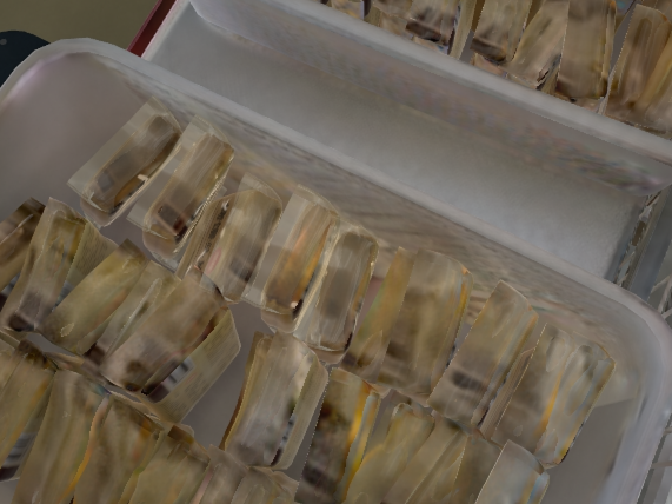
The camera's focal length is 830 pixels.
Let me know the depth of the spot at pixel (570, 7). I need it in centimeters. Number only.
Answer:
38.8
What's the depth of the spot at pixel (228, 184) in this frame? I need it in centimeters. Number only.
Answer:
43.7
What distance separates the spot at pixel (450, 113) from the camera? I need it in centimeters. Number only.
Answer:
43.2
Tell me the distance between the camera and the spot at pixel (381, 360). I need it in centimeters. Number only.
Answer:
35.1
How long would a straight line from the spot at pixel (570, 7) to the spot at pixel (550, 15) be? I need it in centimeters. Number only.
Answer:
1.0
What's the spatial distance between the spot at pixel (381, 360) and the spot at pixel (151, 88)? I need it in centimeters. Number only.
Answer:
16.1
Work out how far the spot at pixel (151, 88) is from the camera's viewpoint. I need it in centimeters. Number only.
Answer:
38.1
